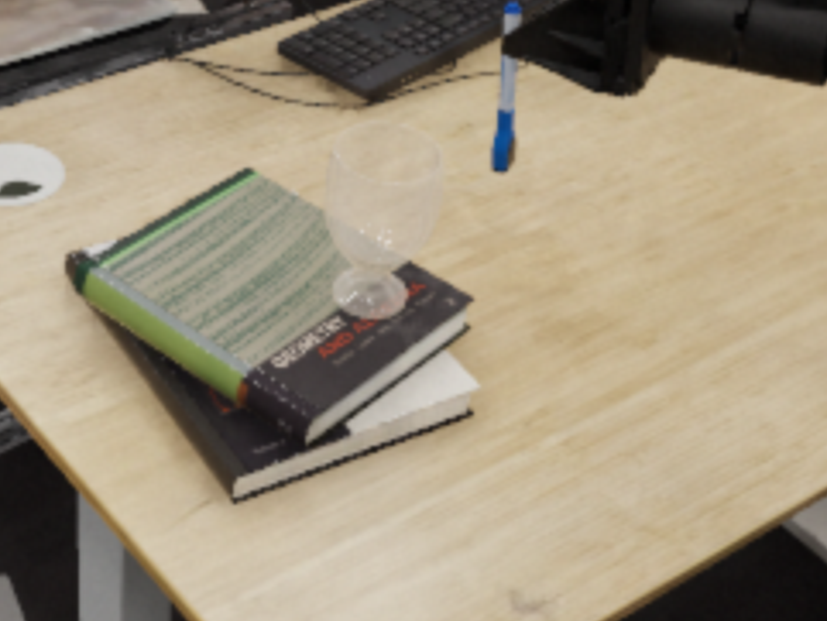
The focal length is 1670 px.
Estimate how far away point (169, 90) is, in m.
1.592
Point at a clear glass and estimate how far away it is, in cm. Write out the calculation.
Pixel: (396, 169)
Edges: (382, 120), (382, 318)
Span in pixels = 318 - 120 = 198 px
Physical span ≈ 14.9 cm
Depth = focal length * physical span / span in pixels = 1670 * 14.9 / 198 = 125.7 cm
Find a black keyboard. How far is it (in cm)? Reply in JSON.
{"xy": [358, 56], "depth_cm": 163.1}
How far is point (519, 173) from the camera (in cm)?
154.6
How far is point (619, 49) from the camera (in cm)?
100.6
